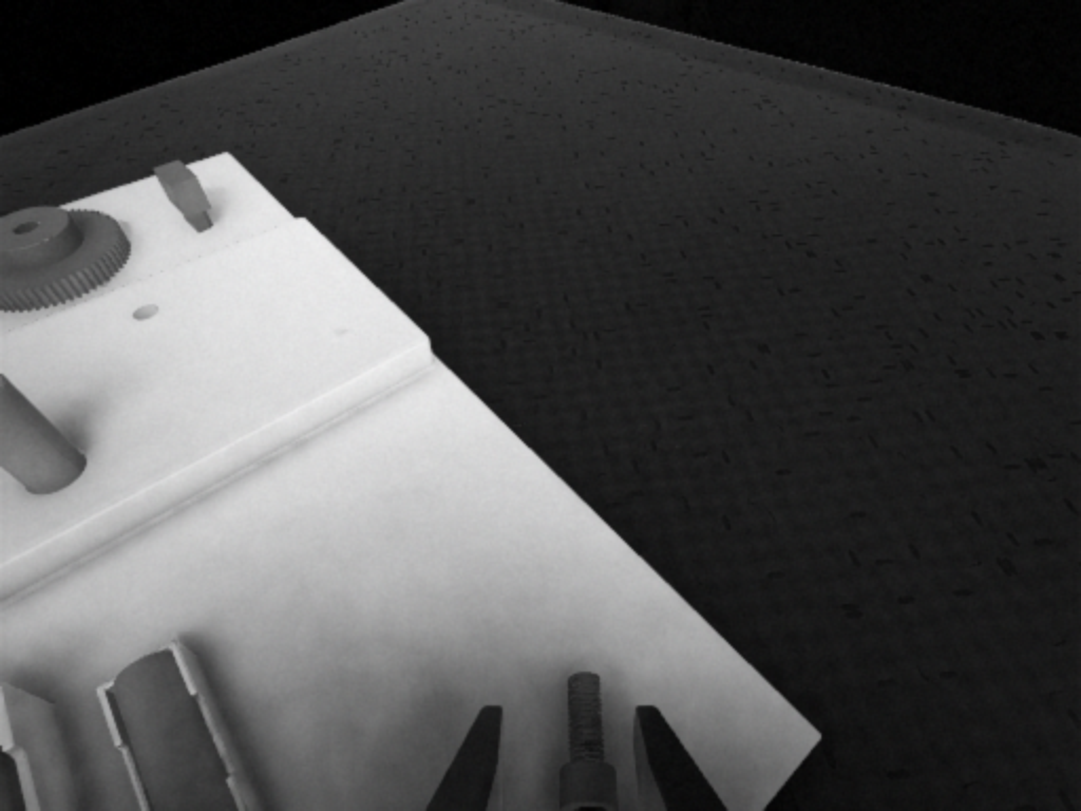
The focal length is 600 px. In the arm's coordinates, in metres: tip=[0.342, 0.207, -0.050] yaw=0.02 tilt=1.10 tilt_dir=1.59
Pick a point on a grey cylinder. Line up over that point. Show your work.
Grey cylinder: at (165, 698)
Where the gripper would land: (565, 753)
Offset right in the picture ≈ -0.093 m
Offset up in the picture ≈ 0.009 m
Picture right, in the arm's axes = (cos(yaw), sin(yaw)) = (cos(0.02), sin(0.02)) = (1.000, 0.020)
Picture up, in the arm's axes = (-sin(yaw), cos(yaw)) = (-0.020, 1.000)
Move = offset right × picture right + offset up × picture up = -0.093 × (1.000, 0.020) + 0.009 × (-0.020, 1.000) = (-0.093, 0.007) m
Goal = tip + move = (0.342, 0.207) + (-0.093, 0.007) = (0.249, 0.214) m
Length of the move = √((-0.093)² + 0.007²) = 0.093 m
Lined up already (within 0.02 m)? 0.093 ≥ 0.02, so no
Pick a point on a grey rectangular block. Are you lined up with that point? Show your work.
Grey rectangular block: at (188, 205)
Where the gripper would land: (565, 753)
Offset right in the picture ≈ -0.166 m
Offset up in the picture ≈ 0.218 m
Picture right, in the arm's axes = (cos(yaw), sin(yaw)) = (cos(0.02), sin(0.02)) = (1.000, 0.020)
Picture up, in the arm's axes = (-sin(yaw), cos(yaw)) = (-0.020, 1.000)
Move = offset right × picture right + offset up × picture up = -0.166 × (1.000, 0.020) + 0.218 × (-0.020, 1.000) = (-0.170, 0.215) m
Goal = tip + move = (0.342, 0.207) + (-0.170, 0.215) = (0.172, 0.422) m
Length of the move = √((-0.170)² + 0.215²) = 0.274 m
Lined up (within 0.02 m)? 0.274 ≥ 0.02, so no
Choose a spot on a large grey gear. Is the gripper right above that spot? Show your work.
Large grey gear: at (49, 252)
Where the gripper would land: (565, 753)
Offset right in the picture ≈ -0.210 m
Offset up in the picture ≈ 0.183 m
Picture right, in the arm's axes = (cos(yaw), sin(yaw)) = (cos(0.02), sin(0.02)) = (1.000, 0.020)
Picture up, in the arm's axes = (-sin(yaw), cos(yaw)) = (-0.020, 1.000)
Move = offset right × picture right + offset up × picture up = -0.210 × (1.000, 0.020) + 0.183 × (-0.020, 1.000) = (-0.214, 0.179) m
Goal = tip + move = (0.342, 0.207) + (-0.214, 0.179) = (0.128, 0.386) m
Length of the move = √((-0.214)² + 0.179²) = 0.279 m
Lined up (within 0.02 m)? 0.279 ≥ 0.02, so no
